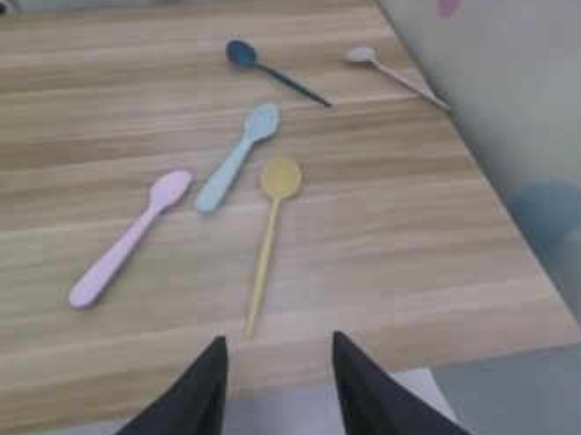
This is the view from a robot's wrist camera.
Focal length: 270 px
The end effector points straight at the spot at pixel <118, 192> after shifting sixteen centimetres to the left and one centimetre up.
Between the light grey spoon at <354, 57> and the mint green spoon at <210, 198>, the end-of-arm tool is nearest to the mint green spoon.
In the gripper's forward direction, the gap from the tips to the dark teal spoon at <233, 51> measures thirty-seven centimetres.
